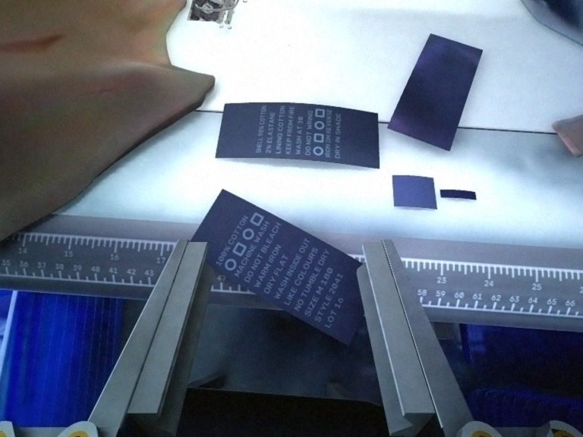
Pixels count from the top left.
Please report the distance between the lens and pixel x=43, y=344. Answer in cm. 55.5
Please report the distance between the lens and the small navy fabric scrap at x=418, y=196. Answer in cm. 17.4
depth of the dark rectangular label at x=253, y=253
Answer in cm. 15.9
Camera distance of the narrow dark fabric scrap at x=445, y=192 in cm? 17.6
